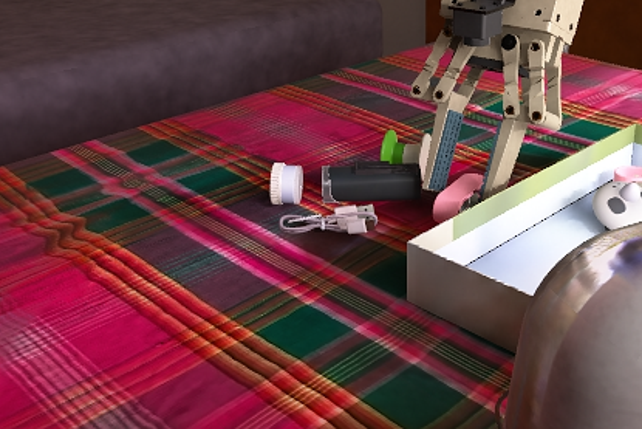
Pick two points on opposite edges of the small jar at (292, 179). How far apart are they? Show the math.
Physical size ≈ 2.5 cm
Opposite edges: (292, 165), (292, 202)
Size in the image = 202 − 165 = 37 px
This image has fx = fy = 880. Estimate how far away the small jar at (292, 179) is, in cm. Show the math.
Distance from the camera = focal length × physical size ÷ size in the image = 880 × 2.5 ÷ 37 = 59.5 cm
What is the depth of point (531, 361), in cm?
26.2
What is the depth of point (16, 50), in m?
1.824
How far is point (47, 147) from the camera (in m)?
1.754
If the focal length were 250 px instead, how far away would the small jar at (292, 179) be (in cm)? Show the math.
Distance from the camera = focal length × physical size ÷ size in the image = 250 × 2.5 ÷ 37 = 16.9 cm
